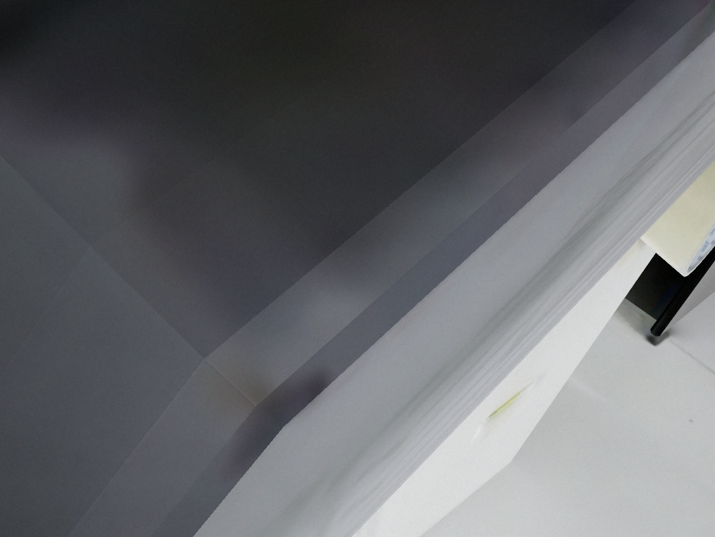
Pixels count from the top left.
Give me the difference in range between point column 517, row 262 and point column 498, row 135, the first being farther. Measure in cm.
2.2 cm
Depth to point column 233, row 42, please. Measure in cm.
6.1 cm
Camera distance of point column 556, row 51, in cm?
6.7 cm
